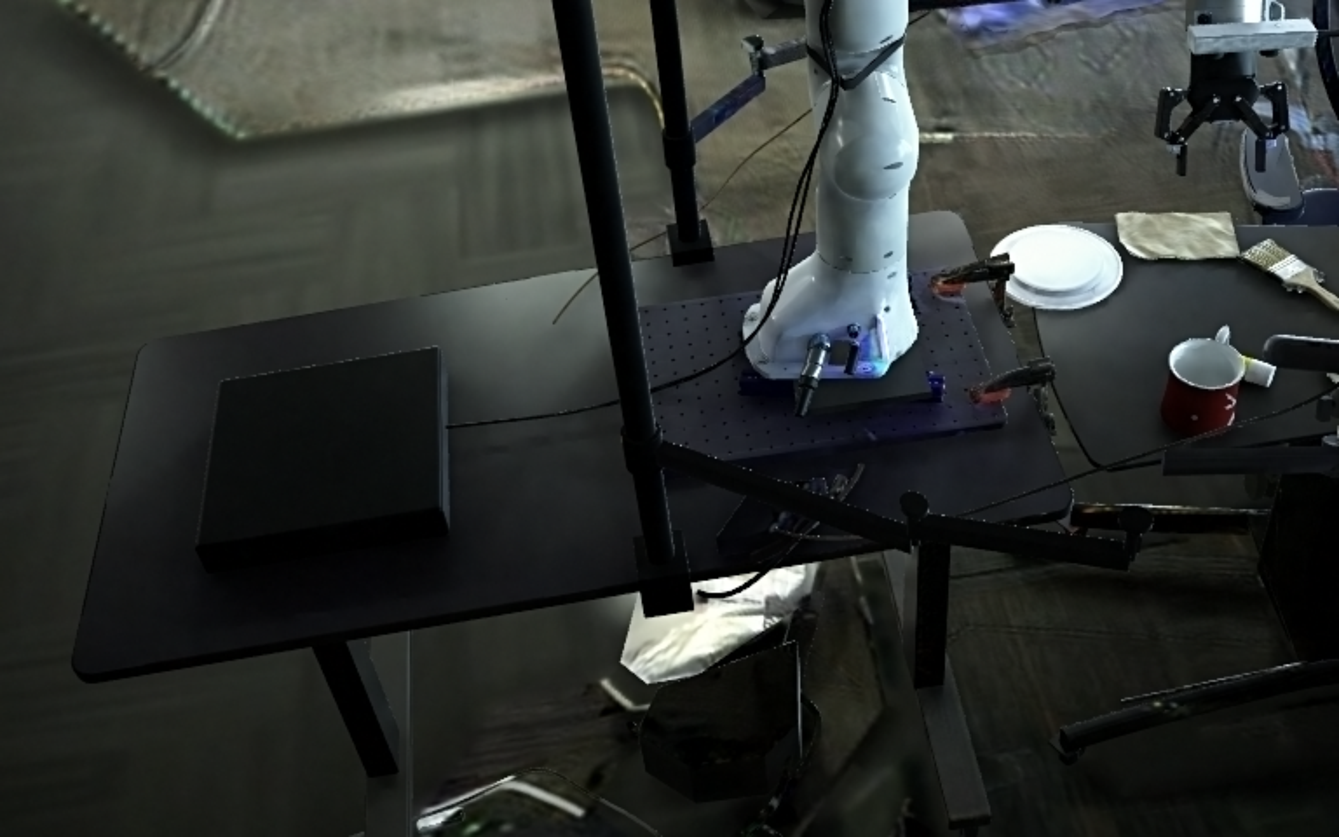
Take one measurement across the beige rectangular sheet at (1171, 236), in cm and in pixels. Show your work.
Physical size: about 16.8 cm
Edges: (1119, 236), (1236, 236)
Size in pixels = 1236 - 1119 = 117 px
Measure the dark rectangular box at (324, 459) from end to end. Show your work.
Physical size: about 30.7 cm
Edges: (204, 478), (447, 440)
Size in pixels = sqrt((447 - 204)^2 + (478 - 440)^2) = 246 px
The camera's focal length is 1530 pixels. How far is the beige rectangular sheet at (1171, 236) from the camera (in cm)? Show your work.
Depth = focal length * physical size / size in pixels = 1530 * 16.8 / 117 = 219.7 cm
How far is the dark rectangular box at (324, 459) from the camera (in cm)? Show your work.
Depth = focal length * physical size / size in pixels = 1530 * 30.7 / 246 = 190.9 cm
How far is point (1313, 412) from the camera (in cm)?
201.6
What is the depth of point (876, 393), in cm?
190.1
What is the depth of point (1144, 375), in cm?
209.5
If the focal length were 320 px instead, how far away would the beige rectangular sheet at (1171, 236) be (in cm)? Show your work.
Depth = focal length * physical size / size in pixels = 320 * 16.8 / 117 = 45.9 cm
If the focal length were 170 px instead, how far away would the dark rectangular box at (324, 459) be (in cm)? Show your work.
Depth = focal length * physical size / size in pixels = 170 * 30.7 / 246 = 21.2 cm
